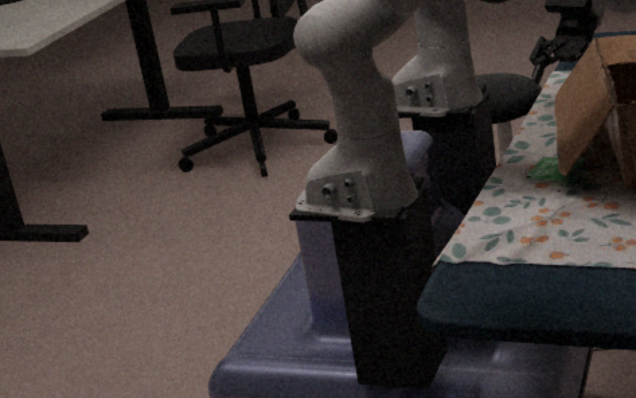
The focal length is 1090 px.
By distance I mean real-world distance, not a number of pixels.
The direct distance between point (459, 14) and point (331, 274) works out to 0.61 meters.
The segment joining point (439, 343) and point (336, 338) has a length of 0.26 meters.
The real-world distance between point (585, 16) and point (592, 240) is approximately 0.67 meters.
The image puts point (439, 343) at a depth of 2.11 meters.
